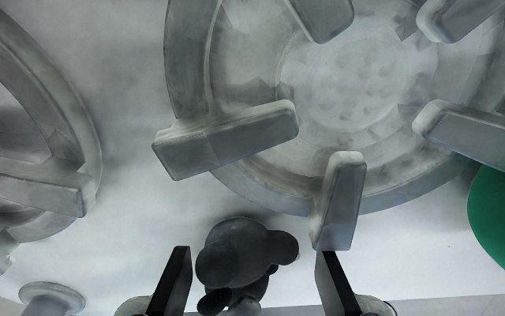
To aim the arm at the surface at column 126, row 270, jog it 85 mm left and 40 mm down.
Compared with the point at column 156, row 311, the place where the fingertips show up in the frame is higher.
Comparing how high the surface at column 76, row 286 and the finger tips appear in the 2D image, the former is lower.
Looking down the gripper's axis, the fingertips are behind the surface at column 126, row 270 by 27 mm.
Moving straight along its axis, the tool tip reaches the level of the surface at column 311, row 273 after 28 mm.
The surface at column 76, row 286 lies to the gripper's left.
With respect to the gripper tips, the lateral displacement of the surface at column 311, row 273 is 40 mm right.
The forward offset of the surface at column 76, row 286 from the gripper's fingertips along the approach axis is 31 mm.
